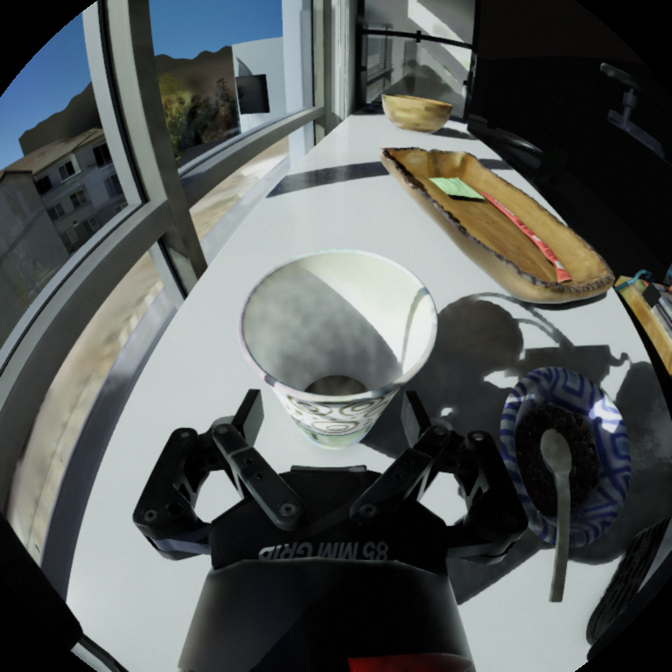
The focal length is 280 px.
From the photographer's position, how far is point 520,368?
0.235 metres

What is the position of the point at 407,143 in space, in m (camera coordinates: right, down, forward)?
(0.233, -0.632, 0.761)

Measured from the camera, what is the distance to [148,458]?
0.181m

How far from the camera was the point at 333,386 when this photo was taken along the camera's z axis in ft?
0.718

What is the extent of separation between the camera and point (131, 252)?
0.314 metres

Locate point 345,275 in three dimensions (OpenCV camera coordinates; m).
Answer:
(0.005, -0.035, 0.159)

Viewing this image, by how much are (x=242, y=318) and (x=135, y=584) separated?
0.220m

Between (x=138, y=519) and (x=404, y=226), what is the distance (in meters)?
0.427

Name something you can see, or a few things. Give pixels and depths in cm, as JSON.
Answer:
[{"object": "coffee beans", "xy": [579, 450], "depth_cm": 16.6}, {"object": "white spoon", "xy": [553, 446], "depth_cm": 18.0}, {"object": "round wooden bowl", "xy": [421, 116], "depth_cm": 82.2}, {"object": "white patterned paper cup", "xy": [336, 341], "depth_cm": 19.9}, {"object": "red packet", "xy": [561, 275], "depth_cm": 29.2}, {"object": "green packet", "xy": [448, 188], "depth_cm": 41.9}]

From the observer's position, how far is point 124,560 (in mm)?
124

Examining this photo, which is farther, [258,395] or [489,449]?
[258,395]

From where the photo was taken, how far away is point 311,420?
0.130 m

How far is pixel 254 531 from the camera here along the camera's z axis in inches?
2.94

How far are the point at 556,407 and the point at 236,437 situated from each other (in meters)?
0.255

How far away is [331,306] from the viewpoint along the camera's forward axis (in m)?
0.176

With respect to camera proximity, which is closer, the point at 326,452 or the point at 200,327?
the point at 326,452

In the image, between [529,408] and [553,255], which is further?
[553,255]

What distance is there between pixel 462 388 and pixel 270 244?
0.287m
